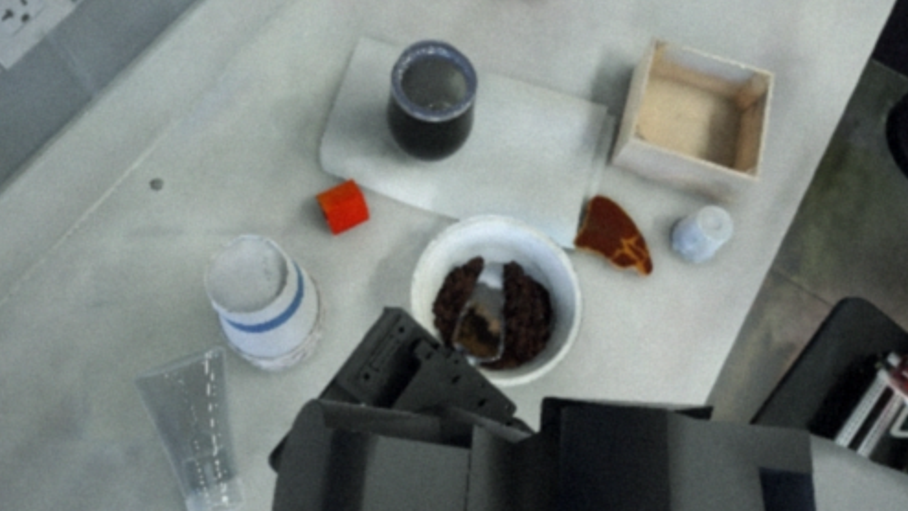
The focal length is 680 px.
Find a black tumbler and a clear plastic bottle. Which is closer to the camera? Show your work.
Black tumbler: pixel (438, 133), depth ≈ 64.2 cm
Clear plastic bottle: pixel (195, 416), depth ≈ 56.6 cm
Comparison: 56.6 < 64.2
Closer to the camera: clear plastic bottle
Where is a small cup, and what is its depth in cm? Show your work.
Position in the image: (701, 234)
Endpoints: (678, 254), (723, 209)
Size in the image = sqrt((723 - 678)^2 + (254 - 209)^2) = 64 px
Actual size ≈ 6.4 cm
Distance = focal length * actual size / size in the image = 680 * 6.4 / 64 = 68.0 cm
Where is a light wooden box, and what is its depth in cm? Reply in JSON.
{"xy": [688, 144], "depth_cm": 75.1}
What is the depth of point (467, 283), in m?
0.646
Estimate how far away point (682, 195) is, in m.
0.731
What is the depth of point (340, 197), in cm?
66.9
